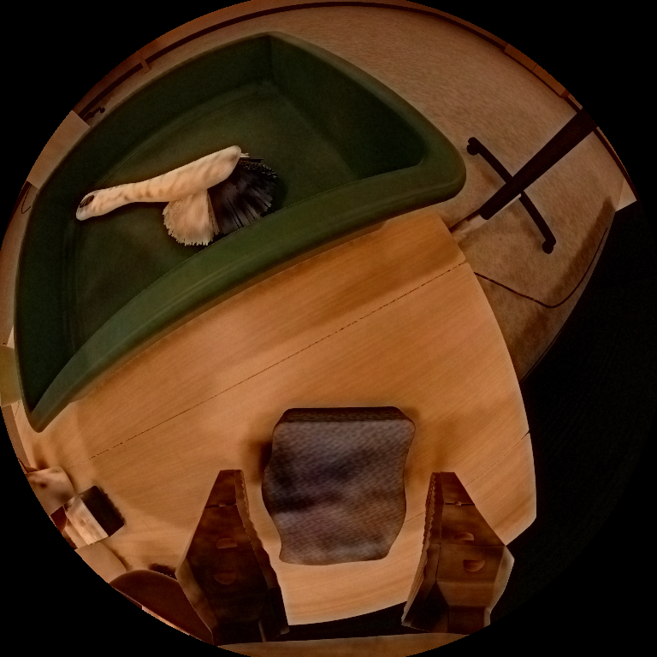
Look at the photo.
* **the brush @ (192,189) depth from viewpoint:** 0.103 m
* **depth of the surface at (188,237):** 0.118 m
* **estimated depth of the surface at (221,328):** 0.132 m
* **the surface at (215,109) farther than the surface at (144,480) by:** 0.023 m
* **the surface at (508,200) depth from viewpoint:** 0.412 m
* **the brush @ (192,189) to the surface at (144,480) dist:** 0.225 m
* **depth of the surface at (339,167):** 0.136 m
